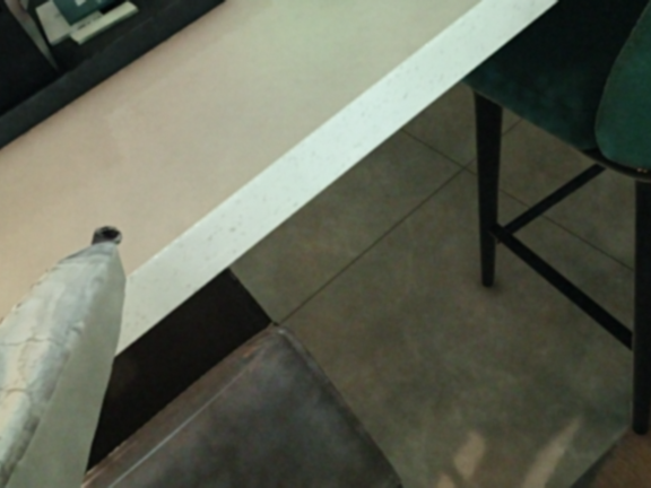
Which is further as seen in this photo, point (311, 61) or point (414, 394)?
point (414, 394)

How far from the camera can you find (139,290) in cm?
37.3

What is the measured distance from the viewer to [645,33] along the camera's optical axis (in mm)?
537

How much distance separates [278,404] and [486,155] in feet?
2.212

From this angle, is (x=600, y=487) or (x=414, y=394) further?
(x=414, y=394)

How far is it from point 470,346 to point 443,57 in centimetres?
88.2

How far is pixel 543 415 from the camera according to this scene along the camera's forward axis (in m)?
1.112

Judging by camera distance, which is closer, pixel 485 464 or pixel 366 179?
pixel 485 464

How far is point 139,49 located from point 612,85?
403 millimetres

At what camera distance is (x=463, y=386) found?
1.185 meters

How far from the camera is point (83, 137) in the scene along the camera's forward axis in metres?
0.458

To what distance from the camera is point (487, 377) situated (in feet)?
3.875

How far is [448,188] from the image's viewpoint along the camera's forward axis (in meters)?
1.471

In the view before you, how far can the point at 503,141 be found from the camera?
1502mm

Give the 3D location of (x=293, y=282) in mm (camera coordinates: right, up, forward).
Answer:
(-67, -82, 1446)

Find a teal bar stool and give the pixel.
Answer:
(606, 75)

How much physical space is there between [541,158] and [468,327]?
0.426 meters

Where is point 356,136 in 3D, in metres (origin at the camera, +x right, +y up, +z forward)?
(0.018, 0.064, 0.409)
